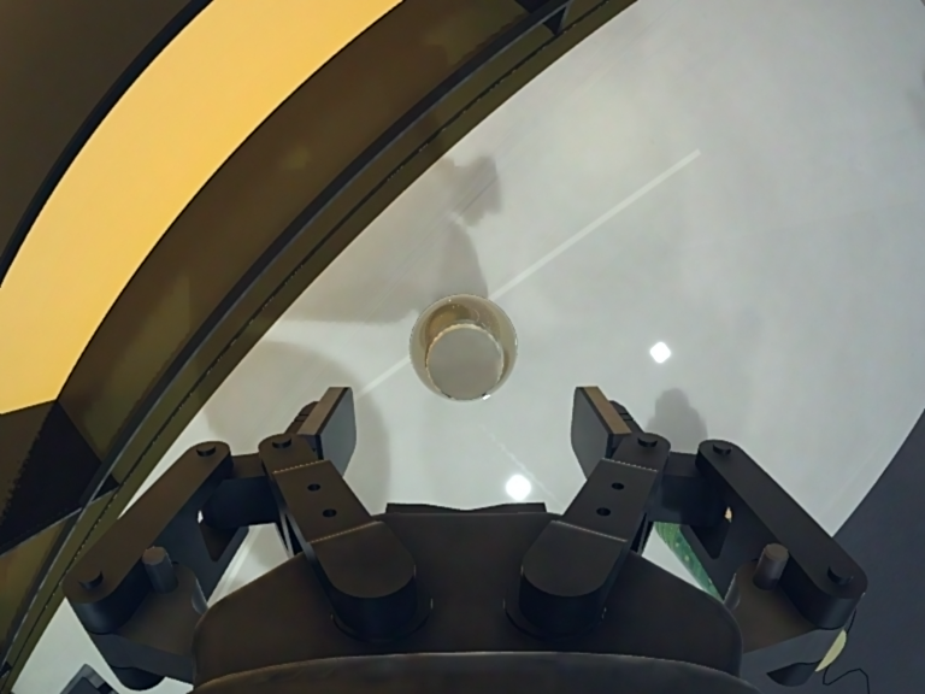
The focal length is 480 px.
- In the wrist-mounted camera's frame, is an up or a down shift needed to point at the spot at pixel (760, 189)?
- up
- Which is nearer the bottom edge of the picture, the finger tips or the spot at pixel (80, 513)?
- the spot at pixel (80, 513)
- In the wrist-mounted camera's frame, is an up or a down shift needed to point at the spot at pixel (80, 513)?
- down
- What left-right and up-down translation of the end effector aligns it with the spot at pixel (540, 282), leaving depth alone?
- right 62 millimeters and up 8 millimeters
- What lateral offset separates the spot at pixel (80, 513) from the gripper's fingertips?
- left 353 millimeters
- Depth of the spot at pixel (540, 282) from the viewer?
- ~371 millimeters
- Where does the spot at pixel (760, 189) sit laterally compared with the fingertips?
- right 274 millimeters
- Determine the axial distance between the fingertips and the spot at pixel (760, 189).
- ~246 millimeters
